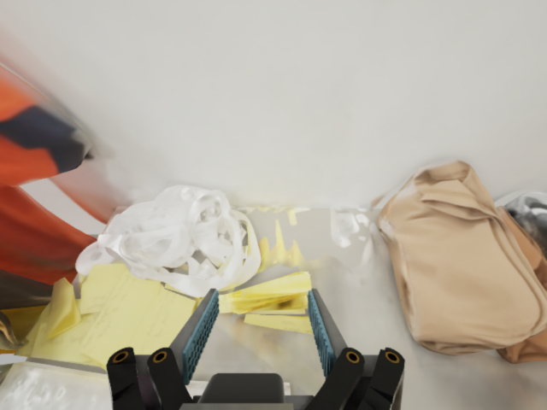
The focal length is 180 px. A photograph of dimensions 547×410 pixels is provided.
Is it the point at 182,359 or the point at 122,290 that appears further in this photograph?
the point at 122,290

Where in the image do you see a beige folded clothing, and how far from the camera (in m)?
(424,235), 0.263 m

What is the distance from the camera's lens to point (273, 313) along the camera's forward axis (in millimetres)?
264

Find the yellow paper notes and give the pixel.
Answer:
(104, 334)

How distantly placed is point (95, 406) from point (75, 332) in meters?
0.095

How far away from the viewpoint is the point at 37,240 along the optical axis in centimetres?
25.9

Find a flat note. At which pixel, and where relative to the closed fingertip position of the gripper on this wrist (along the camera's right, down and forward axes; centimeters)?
[284,308], offset (2.4, 6.7, 9.1)

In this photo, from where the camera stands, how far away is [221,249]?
28.5 centimetres

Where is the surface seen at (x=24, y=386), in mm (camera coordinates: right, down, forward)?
(-294, 214, 212)

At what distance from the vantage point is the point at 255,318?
25.9 centimetres

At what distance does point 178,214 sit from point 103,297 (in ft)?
0.504

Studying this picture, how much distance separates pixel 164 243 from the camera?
10.77 inches

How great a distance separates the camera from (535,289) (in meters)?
0.191

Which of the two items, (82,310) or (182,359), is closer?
(182,359)

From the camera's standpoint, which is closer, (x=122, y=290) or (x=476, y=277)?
(x=476, y=277)

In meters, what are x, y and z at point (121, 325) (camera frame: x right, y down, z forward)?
(-0.207, 0.165, 0.246)

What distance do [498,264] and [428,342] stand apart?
0.419ft

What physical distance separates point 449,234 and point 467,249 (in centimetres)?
2.4

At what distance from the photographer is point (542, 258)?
246 millimetres

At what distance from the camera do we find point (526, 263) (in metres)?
0.213
